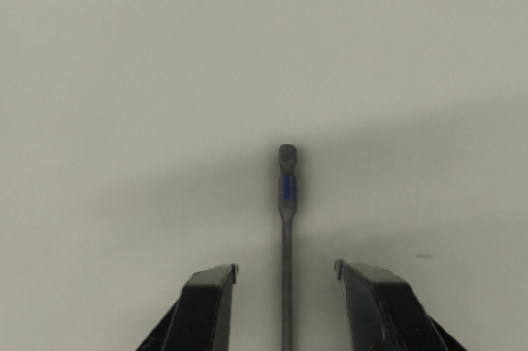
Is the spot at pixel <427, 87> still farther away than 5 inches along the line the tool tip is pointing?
no
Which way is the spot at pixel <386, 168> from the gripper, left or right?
right
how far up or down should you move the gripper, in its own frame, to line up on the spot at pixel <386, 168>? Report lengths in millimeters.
up by 11 millimeters
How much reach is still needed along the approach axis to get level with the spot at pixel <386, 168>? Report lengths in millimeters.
53 millimeters
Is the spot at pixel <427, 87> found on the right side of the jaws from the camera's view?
yes
